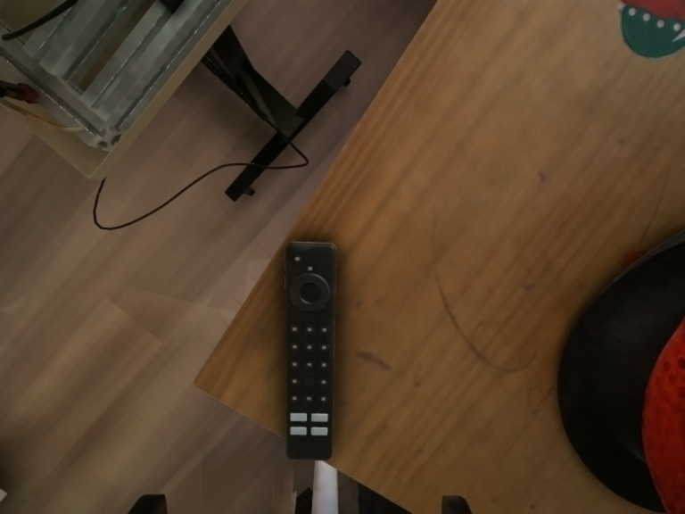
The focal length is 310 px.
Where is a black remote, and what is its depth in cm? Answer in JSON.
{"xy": [307, 338], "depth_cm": 19.8}
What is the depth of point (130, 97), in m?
0.361
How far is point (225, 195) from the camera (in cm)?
113.0
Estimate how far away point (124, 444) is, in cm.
123.5
